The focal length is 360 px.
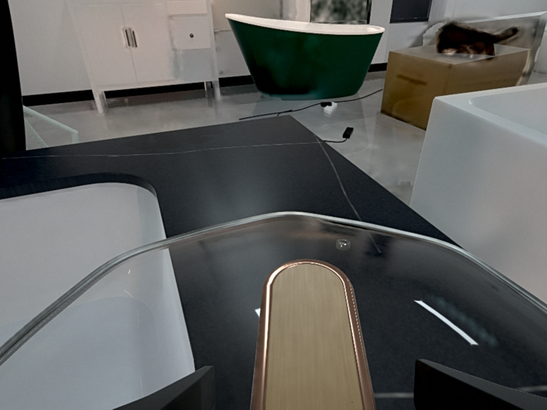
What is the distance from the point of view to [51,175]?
36.3 cm

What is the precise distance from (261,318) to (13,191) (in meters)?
0.34

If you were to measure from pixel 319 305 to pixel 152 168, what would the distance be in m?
0.29

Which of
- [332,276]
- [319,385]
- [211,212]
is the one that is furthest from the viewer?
[211,212]

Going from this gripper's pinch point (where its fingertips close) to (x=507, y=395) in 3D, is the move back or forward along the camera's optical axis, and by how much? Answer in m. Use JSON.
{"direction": "back", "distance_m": 0.041}

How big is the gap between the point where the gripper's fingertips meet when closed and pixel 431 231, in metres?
0.20

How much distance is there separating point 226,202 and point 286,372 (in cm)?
22.4

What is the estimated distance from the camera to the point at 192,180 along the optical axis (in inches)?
13.77

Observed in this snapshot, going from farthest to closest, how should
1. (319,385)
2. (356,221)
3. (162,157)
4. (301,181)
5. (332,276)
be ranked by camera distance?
(162,157) → (301,181) → (356,221) → (332,276) → (319,385)

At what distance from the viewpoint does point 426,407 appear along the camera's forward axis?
0.314 ft

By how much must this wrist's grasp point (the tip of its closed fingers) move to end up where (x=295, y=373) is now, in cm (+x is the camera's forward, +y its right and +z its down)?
(-0.4, -0.6, -0.5)

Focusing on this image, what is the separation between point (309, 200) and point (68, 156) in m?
0.28

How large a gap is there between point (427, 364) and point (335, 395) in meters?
0.03

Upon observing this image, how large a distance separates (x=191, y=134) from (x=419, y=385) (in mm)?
406

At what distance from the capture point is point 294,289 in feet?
0.43

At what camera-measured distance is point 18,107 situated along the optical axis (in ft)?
2.74

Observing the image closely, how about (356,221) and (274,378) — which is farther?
(356,221)

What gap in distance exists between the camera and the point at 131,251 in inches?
9.44

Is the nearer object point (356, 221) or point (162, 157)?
point (356, 221)

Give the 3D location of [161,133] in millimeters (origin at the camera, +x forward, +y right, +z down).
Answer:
(456, -140, -90)

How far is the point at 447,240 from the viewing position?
0.26m

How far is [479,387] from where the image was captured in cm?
7.1

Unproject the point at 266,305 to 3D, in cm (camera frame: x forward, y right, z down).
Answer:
(12.4, -0.2, 3.5)

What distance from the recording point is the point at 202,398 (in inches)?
3.66

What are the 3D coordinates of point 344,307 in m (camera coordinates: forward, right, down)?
(0.123, 0.024, 0.035)

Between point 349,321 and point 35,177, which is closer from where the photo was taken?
point 349,321

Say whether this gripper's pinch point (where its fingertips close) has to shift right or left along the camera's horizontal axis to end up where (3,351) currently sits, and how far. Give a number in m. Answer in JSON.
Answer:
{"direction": "left", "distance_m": 0.142}
